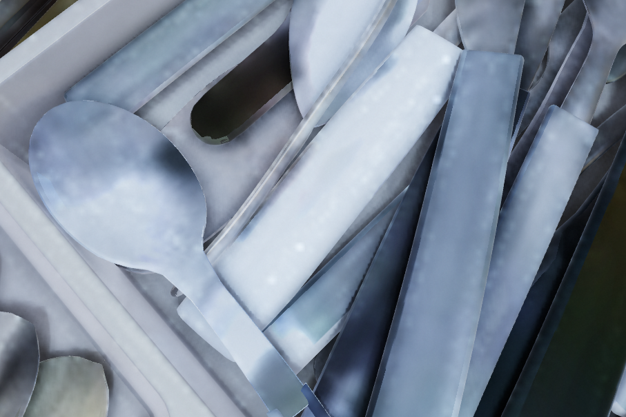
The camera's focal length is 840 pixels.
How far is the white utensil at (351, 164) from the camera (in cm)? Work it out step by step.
True size ≈ 2.1 cm
Opposite edges: (315, 135), (380, 187)
Size in the image = √((380 - 315)² + (187 - 135)²) = 83 px
Distance = focal length × true size / size in the image = 840 × 2.1 / 83 = 21.3 cm
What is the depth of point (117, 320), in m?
0.175
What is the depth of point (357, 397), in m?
0.189
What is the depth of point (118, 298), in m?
0.180
